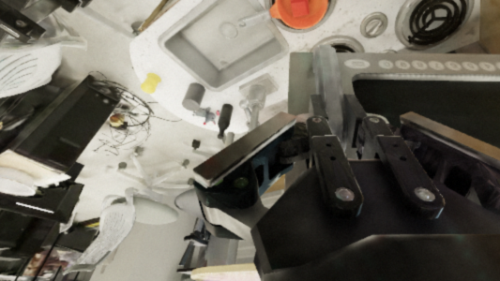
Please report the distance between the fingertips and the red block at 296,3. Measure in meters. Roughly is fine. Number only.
0.30
